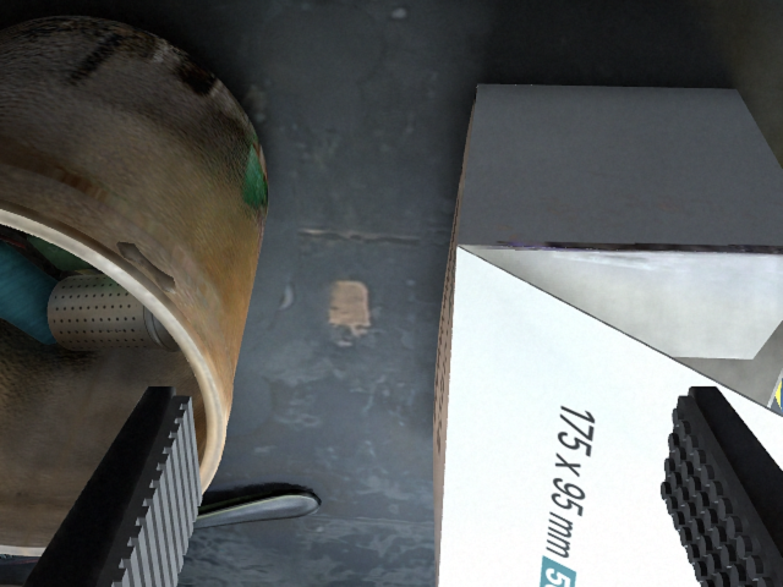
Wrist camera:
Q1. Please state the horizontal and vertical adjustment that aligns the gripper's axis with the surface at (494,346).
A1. To line the gripper up with the surface at (494,346) in its own frame, it should move 24 millimetres right and 38 millimetres down.

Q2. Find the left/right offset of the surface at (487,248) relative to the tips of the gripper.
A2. 20 millimetres right, roughly.

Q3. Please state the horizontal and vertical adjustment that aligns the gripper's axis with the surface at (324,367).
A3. The gripper should go 39 millimetres left and 125 millimetres down.

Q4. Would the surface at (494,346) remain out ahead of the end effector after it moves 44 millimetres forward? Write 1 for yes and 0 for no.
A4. 1

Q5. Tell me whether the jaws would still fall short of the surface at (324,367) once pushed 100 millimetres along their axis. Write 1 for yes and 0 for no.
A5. 1

